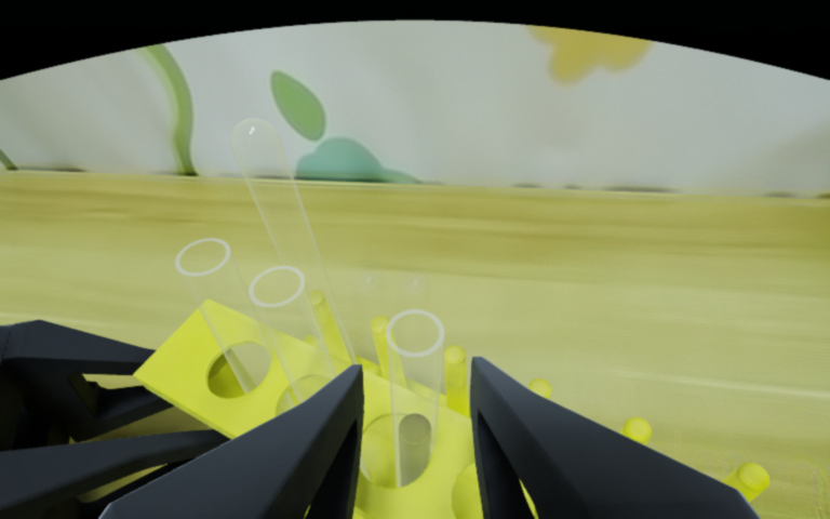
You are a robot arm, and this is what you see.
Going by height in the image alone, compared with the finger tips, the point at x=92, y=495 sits lower.
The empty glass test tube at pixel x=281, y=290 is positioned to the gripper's left.
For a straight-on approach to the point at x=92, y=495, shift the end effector 6 inches to the left and 5 inches down.
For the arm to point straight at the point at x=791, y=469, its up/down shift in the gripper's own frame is 3 inches down.
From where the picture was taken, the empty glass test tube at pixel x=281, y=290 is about 5 inches away.
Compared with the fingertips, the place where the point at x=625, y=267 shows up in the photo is higher.
